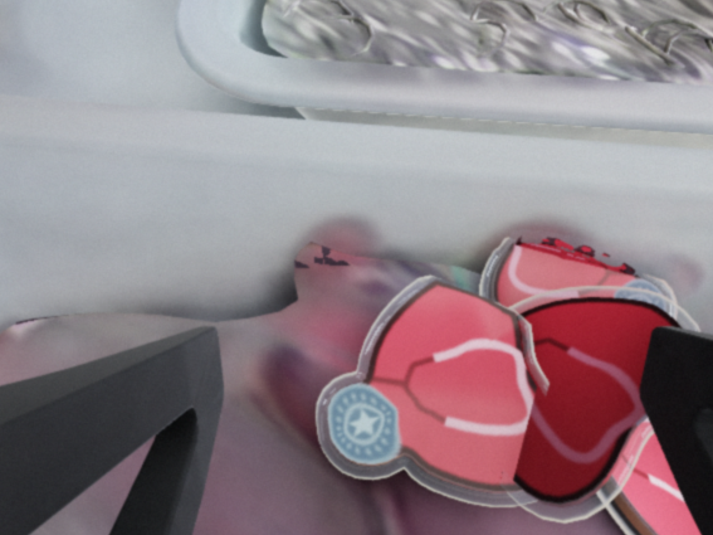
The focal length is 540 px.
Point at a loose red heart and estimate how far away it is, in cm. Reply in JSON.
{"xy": [436, 409], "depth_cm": 12.1}
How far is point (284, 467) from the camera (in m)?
0.133
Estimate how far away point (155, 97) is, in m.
0.280
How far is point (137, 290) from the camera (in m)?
0.181
